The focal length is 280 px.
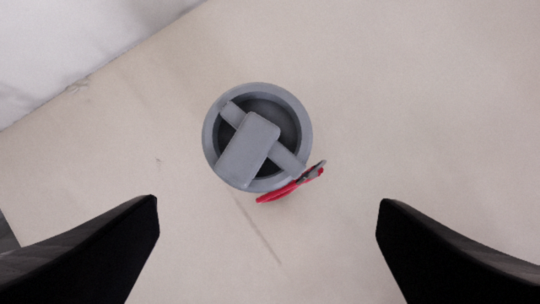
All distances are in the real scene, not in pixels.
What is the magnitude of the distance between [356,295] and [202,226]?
0.619 ft

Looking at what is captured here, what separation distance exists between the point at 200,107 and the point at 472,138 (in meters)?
0.33

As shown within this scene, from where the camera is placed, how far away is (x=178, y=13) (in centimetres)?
35.1

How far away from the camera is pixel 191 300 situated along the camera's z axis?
1.021ft

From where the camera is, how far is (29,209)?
1.063 ft

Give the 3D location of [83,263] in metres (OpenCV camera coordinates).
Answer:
(-0.050, 0.030, 0.076)

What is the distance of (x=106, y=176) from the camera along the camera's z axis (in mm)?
329

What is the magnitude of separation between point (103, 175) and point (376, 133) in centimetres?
32.6

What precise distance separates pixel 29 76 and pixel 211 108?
9.53 inches

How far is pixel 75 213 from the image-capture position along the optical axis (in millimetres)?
323

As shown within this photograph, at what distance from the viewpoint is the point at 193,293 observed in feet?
1.02

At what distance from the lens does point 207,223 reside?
32.2 cm

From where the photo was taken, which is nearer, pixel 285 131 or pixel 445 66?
pixel 285 131

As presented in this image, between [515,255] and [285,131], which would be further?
[515,255]

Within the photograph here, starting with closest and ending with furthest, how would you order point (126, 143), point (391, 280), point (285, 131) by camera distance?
point (285, 131) < point (391, 280) < point (126, 143)

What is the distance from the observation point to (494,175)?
32.9 cm

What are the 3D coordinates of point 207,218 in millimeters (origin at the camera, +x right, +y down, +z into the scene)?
(-72, 76, 323)
